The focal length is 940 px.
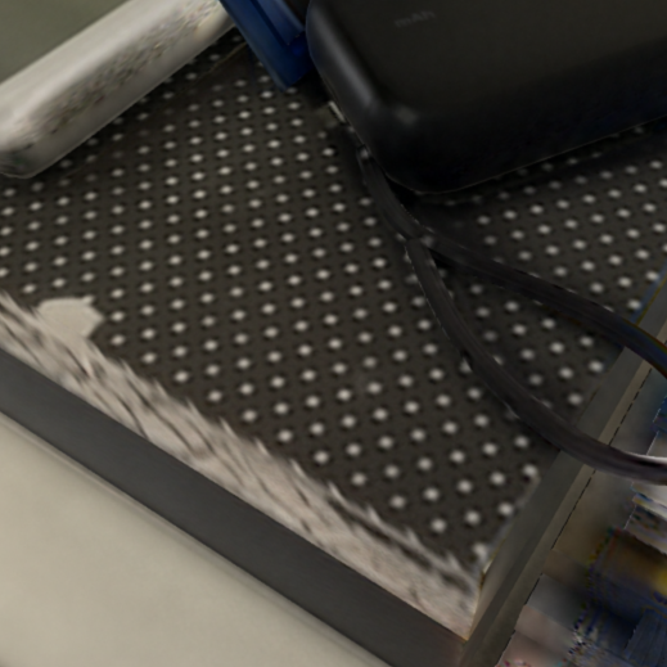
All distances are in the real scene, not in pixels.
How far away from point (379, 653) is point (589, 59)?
139 millimetres

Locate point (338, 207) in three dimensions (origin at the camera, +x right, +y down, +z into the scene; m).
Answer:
(0.001, -0.024, 0.184)

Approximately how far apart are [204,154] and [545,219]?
0.228ft

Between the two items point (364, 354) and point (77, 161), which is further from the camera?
point (77, 161)

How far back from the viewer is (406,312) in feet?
0.550

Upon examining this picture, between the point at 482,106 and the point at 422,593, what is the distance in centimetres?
8.6

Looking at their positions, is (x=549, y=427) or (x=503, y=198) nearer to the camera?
(x=549, y=427)

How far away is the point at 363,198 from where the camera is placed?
0.608ft

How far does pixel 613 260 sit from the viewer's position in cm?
17.5

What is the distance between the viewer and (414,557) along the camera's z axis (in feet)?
0.490

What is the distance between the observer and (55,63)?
0.587 ft

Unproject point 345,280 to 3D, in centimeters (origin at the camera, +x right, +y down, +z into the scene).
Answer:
(0.2, -1.0, 17.2)

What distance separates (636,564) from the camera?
0.188 m

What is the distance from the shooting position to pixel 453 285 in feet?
0.562

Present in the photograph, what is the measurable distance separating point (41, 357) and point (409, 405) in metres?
0.078

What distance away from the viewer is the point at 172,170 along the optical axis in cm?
19.1

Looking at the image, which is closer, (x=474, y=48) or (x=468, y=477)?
(x=468, y=477)

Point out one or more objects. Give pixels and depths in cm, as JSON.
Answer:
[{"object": "black power bank", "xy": [498, 23], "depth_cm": 18.3}]
